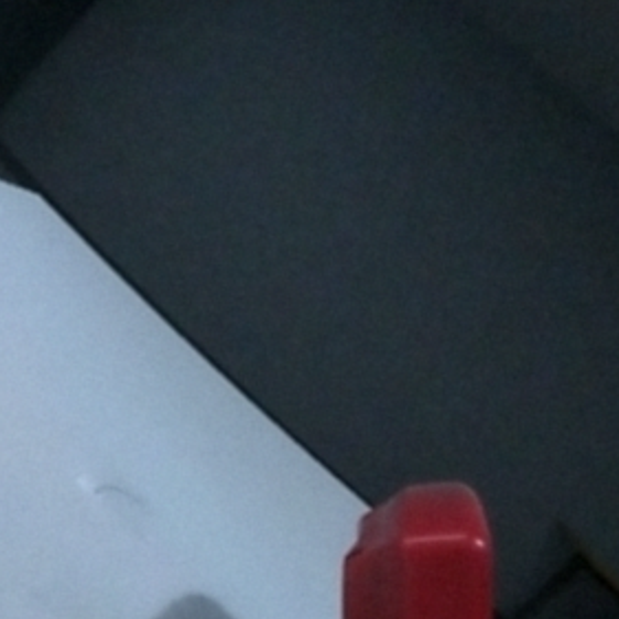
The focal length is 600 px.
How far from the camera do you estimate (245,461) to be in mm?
530

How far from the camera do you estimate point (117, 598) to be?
24.7cm

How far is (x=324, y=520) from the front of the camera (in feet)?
1.773

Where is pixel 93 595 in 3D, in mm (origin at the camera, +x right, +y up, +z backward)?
(-102, -121, -237)

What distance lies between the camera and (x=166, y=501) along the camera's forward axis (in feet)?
1.192

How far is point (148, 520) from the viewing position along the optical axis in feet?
1.074

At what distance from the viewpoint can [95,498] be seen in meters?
0.307

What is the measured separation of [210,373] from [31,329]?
0.288 metres

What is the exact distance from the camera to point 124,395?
18.00 inches

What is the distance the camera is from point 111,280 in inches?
27.60

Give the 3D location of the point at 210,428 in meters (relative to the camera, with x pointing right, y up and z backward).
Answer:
(-0.092, -0.105, -0.537)

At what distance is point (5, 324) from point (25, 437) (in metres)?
0.125

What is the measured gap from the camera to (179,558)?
315 mm

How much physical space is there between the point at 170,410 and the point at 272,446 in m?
0.159

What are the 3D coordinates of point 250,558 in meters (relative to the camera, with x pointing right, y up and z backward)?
(-0.044, -0.162, -0.374)
